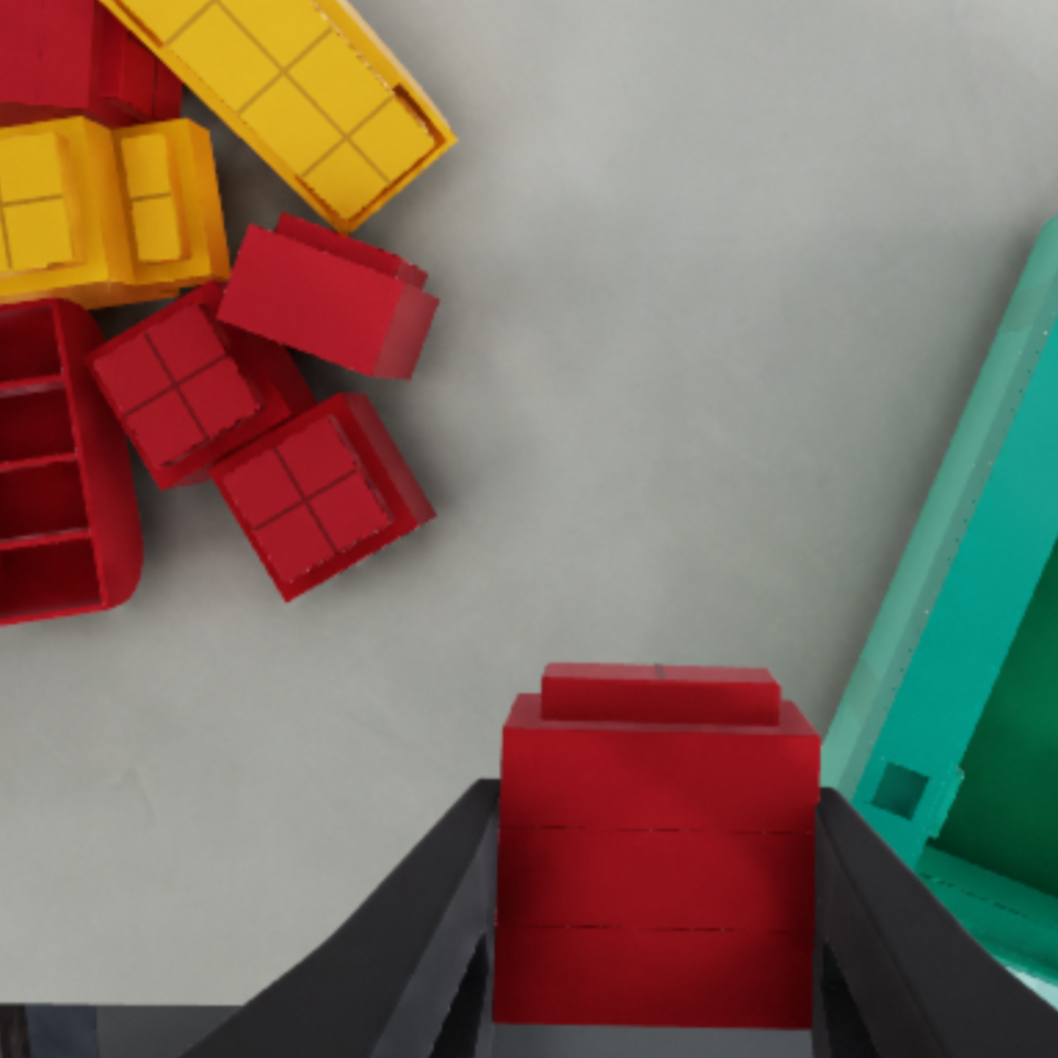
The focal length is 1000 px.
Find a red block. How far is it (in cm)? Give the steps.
Location: (705, 918)
Edge pixels: (651, 1027), (663, 665)
Apparent size = √((663 − 651)² + (1027 − 665)²) = 362 px
Actual size ≈ 3.5 cm
Distance from the camera = focal length × actual size ÷ apparent size = 1000 × 3.5 ÷ 362 = 9.7 cm
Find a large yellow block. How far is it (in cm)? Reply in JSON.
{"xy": [263, 45], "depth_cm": 18.4}
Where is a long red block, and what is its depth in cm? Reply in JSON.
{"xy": [26, 418], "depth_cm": 21.8}
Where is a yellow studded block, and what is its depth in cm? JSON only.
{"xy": [95, 244], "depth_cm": 19.3}
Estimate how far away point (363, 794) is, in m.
0.227
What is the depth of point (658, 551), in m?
0.223
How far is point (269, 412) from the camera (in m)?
0.203
